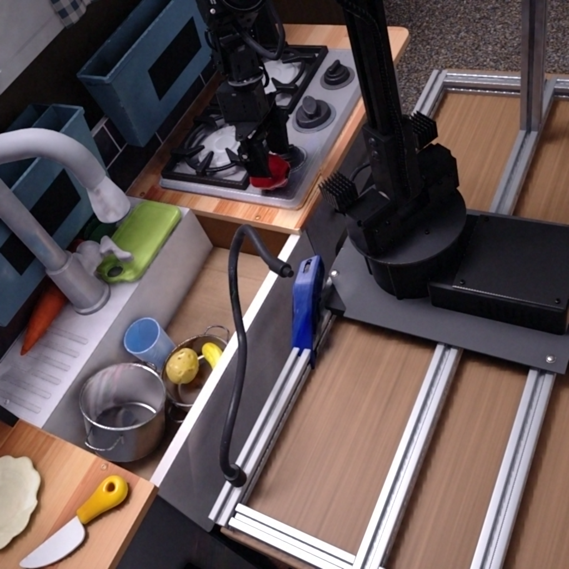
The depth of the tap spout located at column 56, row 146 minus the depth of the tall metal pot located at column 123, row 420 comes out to -18 centimeters.
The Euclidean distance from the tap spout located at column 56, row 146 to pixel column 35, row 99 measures 28 centimeters.
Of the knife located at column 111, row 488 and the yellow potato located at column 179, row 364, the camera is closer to the knife.
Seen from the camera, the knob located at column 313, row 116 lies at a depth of 80 centimeters.
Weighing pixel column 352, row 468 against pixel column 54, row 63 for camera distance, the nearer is pixel column 352, row 468.
